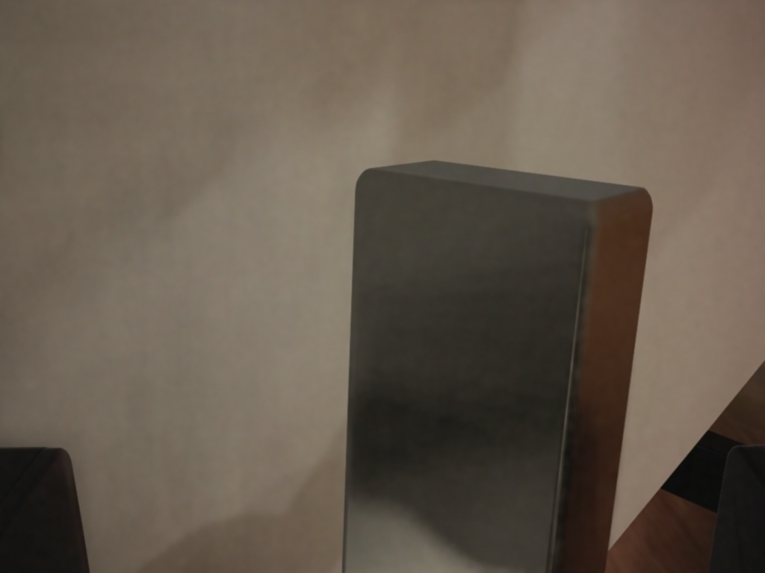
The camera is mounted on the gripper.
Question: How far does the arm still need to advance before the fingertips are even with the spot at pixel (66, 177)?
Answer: 3.2 centimeters.

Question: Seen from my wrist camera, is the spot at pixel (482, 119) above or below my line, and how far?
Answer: Up: 2.0 centimeters.

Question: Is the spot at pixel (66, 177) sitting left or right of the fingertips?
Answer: Left.

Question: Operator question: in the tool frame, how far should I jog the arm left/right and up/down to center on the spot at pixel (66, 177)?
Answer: Left: 3.8 centimeters / up: 2.4 centimeters.

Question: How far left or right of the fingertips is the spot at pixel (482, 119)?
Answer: Right: 1.9 centimeters.

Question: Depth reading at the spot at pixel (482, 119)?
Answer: 16.7 centimeters.

